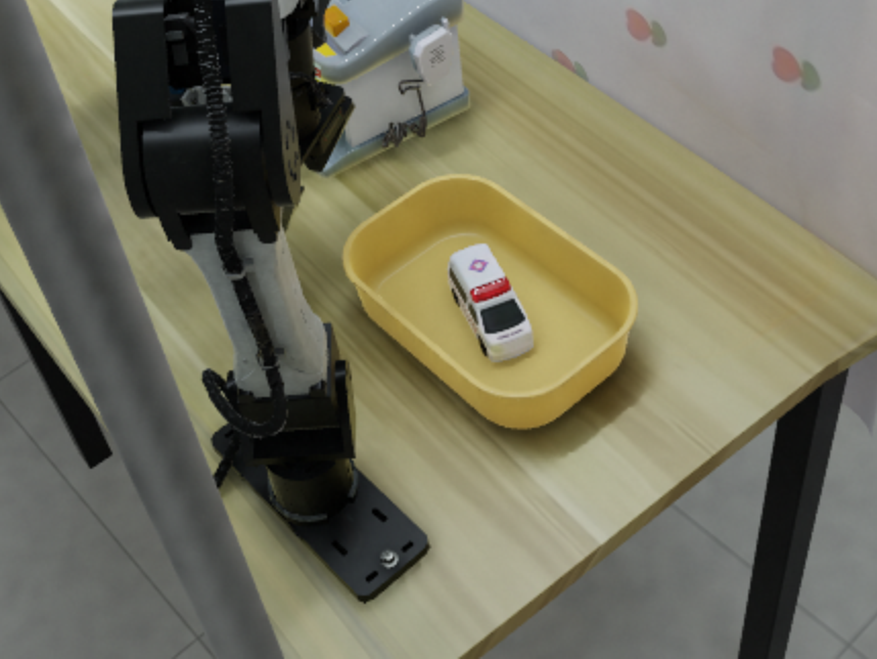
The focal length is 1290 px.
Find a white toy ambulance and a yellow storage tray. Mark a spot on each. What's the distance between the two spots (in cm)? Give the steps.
White toy ambulance: at (514, 332), depth ≈ 107.1 cm
Yellow storage tray: at (524, 393), depth ≈ 98.5 cm
Offset across the image ≈ 3.9 cm
Depth offset = 107.1 - 98.5 = 8.6 cm
Total distance = sqrt(offset across the image^2 + depth offset^2) = sqrt(3.9^2 + 8.6^2) = 9.4 cm
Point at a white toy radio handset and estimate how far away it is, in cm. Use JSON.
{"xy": [424, 46], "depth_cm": 118.0}
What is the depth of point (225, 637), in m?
0.474
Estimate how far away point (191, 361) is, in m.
1.125
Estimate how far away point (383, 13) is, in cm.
120.3
